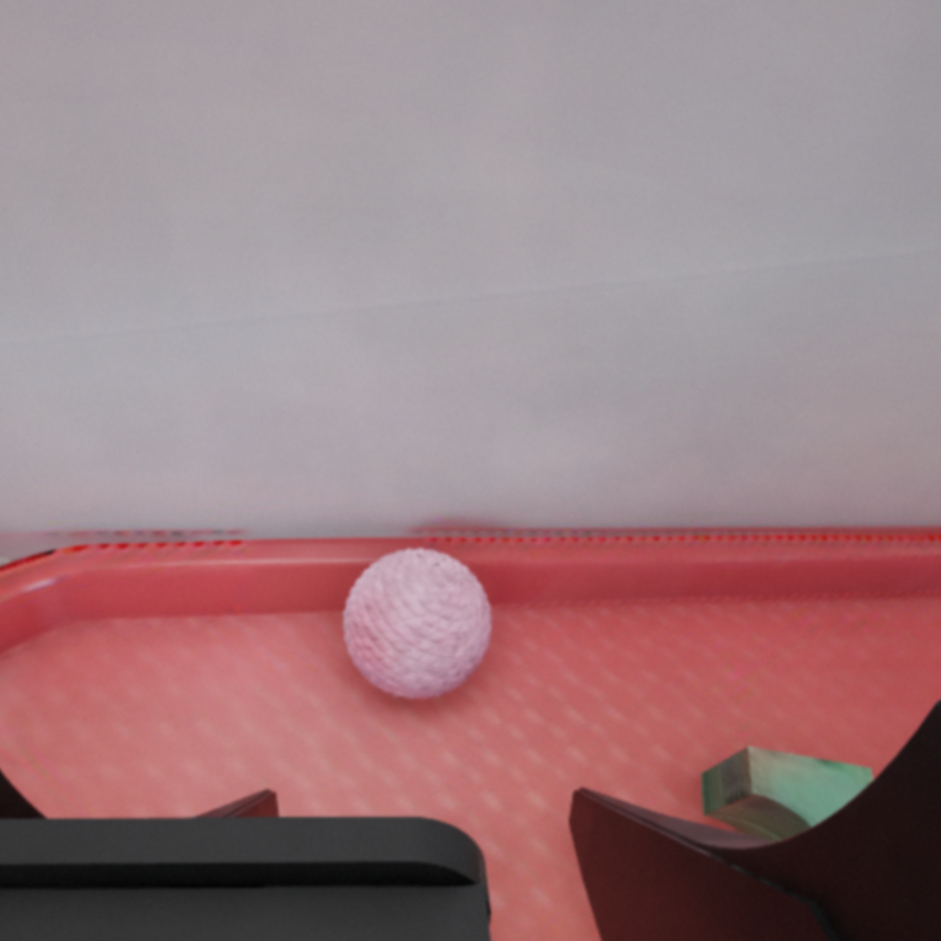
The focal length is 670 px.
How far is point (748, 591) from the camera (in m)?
0.209
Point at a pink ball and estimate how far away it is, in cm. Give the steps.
Pixel: (388, 621)
Opposite edges: (409, 697), (425, 549)
Span in the image = √((425 - 409)² + (697 - 549)²) = 149 px
True span ≈ 3.9 cm
Depth = focal length × true span / span in the image = 670 × 3.9 / 149 = 17.5 cm
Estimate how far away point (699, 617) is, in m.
0.206
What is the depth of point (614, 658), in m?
0.198
